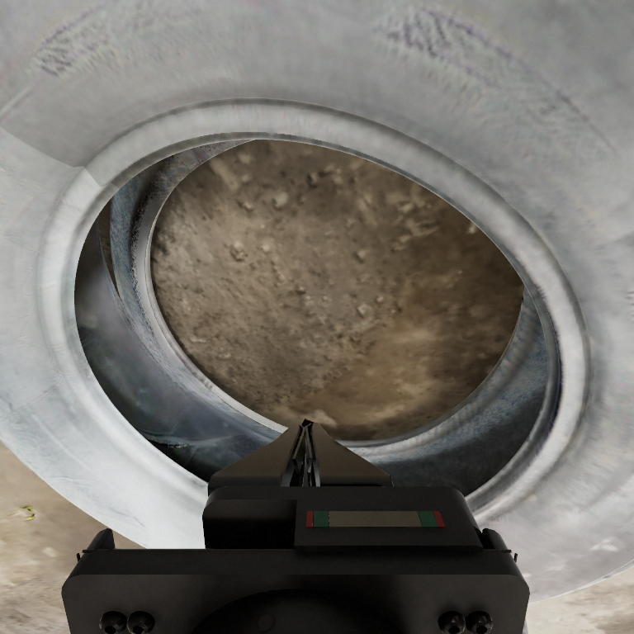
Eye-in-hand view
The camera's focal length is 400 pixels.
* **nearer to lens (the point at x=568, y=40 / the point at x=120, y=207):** The point at x=568, y=40.
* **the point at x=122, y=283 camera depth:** 42 cm.
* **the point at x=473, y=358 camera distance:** 41 cm.
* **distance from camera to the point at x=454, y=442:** 43 cm.
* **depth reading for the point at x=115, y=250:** 40 cm.
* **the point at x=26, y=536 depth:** 83 cm.
